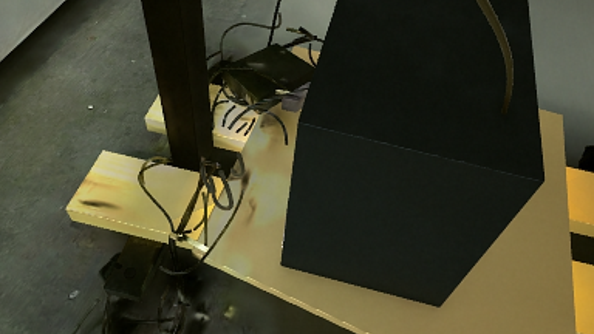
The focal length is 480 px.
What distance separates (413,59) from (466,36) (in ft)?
0.317

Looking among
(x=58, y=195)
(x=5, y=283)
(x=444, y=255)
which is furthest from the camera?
(x=58, y=195)

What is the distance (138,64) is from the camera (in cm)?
120.2

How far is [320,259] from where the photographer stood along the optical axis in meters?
0.706

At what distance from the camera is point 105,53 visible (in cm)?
121.7

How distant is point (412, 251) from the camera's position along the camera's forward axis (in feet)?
2.069

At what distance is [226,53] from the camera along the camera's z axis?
1.258 metres

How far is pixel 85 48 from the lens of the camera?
4.006 ft

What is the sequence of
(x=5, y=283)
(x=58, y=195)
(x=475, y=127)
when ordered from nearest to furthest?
(x=475, y=127) → (x=5, y=283) → (x=58, y=195)

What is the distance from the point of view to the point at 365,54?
578 millimetres

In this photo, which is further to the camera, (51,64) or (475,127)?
(51,64)

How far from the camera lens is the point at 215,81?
1098mm

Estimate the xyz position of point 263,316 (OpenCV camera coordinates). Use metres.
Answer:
(-0.058, 0.261, 0.825)

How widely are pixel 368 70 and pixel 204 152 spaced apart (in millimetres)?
449

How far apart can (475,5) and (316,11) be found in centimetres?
80.1

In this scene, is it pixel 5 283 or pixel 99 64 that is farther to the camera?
pixel 99 64

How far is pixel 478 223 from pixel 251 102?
53.8 cm

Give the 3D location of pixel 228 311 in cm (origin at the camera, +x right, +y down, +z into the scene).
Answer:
(-12.0, 25.2, 82.5)

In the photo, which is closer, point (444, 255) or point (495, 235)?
point (495, 235)

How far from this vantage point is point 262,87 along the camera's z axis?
37.23 inches

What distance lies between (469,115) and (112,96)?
2.853 ft

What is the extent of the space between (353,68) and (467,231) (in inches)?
9.38

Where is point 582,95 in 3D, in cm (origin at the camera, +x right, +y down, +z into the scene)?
(77.4, -19.5, 128.0)
